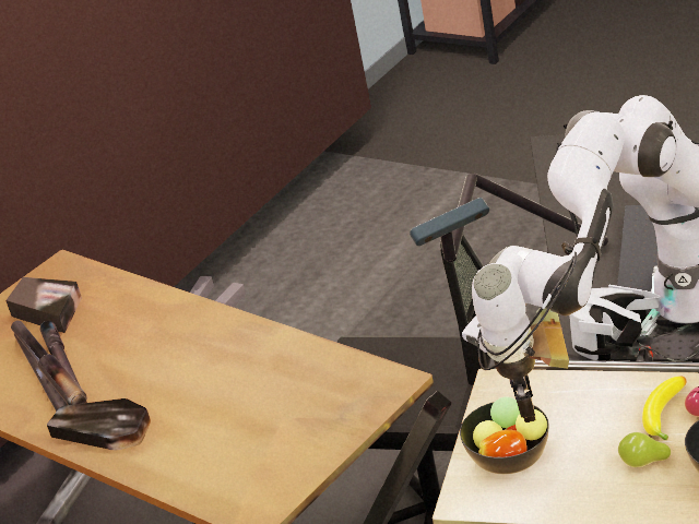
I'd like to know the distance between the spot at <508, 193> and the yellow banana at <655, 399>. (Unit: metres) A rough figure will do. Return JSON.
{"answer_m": 0.8}
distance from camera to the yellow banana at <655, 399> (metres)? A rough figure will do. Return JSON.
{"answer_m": 3.0}
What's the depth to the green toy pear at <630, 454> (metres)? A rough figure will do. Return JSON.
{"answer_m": 2.8}
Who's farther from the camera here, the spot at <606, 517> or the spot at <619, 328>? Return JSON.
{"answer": "spot at <619, 328>"}
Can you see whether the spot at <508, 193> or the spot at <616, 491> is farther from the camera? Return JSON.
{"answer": "spot at <508, 193>"}
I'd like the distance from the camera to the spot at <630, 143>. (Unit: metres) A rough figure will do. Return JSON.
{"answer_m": 2.9}
